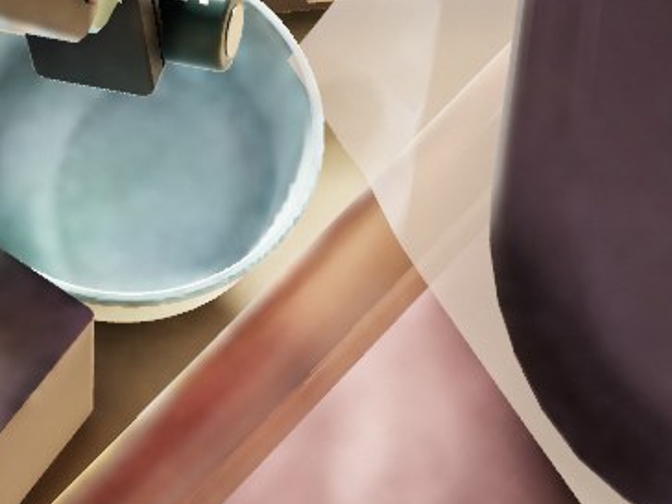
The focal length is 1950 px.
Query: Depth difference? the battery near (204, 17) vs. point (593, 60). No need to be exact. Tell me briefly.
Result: Depth-wise, the battery near (204, 17) exceeds point (593, 60) by 12 cm.
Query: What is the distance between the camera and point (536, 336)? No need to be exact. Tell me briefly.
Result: In camera coordinates, point (536, 336) has a depth of 18 cm.
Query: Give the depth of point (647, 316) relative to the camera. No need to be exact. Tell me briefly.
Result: Seen from the camera, point (647, 316) lies at a depth of 18 cm.
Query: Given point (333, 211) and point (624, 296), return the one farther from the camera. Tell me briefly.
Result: Between point (333, 211) and point (624, 296), the one lying at greater depth is point (333, 211).
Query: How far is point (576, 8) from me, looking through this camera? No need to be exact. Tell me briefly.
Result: In this image, the depth of point (576, 8) is roughly 20 cm.
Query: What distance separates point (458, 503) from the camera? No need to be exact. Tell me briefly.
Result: The depth of point (458, 503) is 19 cm.
